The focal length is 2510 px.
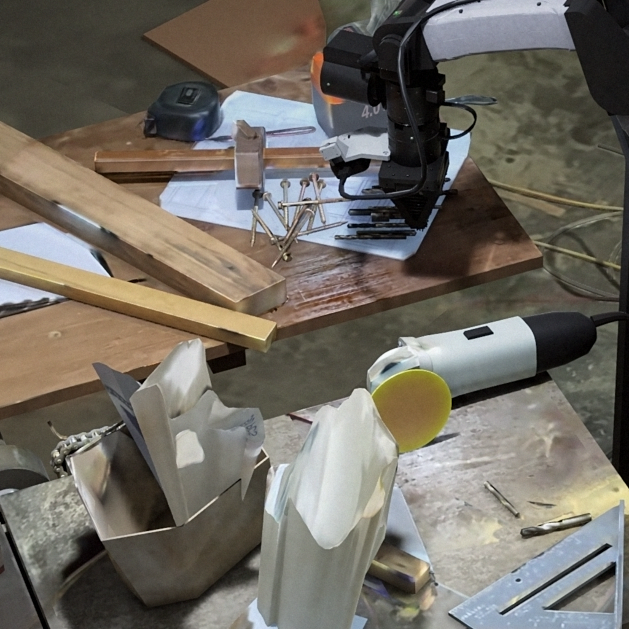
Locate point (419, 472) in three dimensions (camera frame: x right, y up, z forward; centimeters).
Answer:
(11.0, -16.5, 263.3)

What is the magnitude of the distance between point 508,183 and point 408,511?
6.425 ft

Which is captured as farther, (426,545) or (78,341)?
(78,341)

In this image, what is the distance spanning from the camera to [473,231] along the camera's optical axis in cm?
292.3

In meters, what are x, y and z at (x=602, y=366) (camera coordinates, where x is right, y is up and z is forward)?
(0.467, -0.084, 4.066)

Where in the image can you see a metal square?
(595, 536)

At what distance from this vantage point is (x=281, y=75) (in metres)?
3.187

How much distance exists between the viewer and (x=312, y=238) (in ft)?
9.594

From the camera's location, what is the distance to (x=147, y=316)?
281.8cm

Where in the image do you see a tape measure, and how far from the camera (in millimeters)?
(175, 110), 3065 millimeters

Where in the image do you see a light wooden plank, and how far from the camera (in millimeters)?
(82, 289), 2840 millimeters

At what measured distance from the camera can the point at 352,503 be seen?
2408 mm

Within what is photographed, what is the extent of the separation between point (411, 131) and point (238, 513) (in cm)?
47.7

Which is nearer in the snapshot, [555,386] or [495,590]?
[495,590]

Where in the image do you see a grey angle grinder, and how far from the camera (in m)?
(475, 354), 2.682 m

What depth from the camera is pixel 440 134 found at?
8.950ft

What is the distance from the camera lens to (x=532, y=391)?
2722 mm

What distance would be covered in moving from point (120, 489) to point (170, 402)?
0.178 m

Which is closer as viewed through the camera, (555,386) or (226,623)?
(226,623)

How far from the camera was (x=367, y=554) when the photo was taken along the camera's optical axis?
2.357 m

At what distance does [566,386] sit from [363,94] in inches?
55.83
